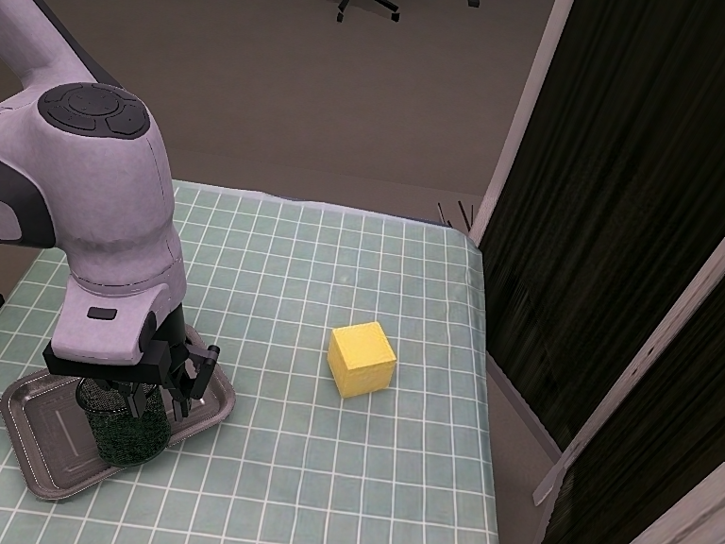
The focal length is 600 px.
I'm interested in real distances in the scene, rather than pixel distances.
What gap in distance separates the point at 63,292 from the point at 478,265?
69.1 centimetres

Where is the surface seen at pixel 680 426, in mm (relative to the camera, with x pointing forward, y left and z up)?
(785, -415, -202)

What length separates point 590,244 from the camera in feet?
3.984

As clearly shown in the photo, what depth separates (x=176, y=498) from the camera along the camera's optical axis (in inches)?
27.82

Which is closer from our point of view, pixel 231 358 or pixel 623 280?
pixel 231 358

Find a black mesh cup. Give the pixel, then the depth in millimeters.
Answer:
(137, 451), 720 millimeters

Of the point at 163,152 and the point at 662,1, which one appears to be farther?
the point at 662,1

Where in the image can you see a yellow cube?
(347,360)

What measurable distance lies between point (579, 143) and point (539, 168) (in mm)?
131

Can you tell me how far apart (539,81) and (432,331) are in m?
0.626

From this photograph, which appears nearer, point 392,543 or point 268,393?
point 392,543

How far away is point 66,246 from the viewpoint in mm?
453

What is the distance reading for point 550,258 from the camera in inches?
52.33

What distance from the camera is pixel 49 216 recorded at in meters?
0.432

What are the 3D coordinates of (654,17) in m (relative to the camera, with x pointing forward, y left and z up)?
(0.988, -0.480, 0.418)

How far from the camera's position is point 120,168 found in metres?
0.406

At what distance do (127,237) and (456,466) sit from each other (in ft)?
1.758

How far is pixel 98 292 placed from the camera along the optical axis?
1.532 feet

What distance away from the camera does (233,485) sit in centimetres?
72.7
